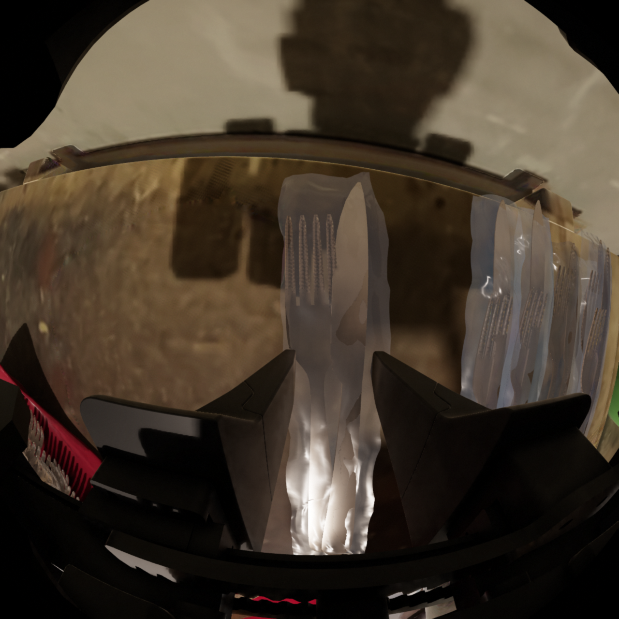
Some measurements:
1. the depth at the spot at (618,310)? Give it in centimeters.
Its depth is about 14.6 centimeters.
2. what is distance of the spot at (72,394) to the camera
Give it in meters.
The depth is 0.145 meters.
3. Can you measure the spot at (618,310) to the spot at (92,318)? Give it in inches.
The distance is about 16.8 inches.
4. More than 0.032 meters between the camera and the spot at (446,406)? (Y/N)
Y
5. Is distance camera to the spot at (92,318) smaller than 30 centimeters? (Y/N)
Y
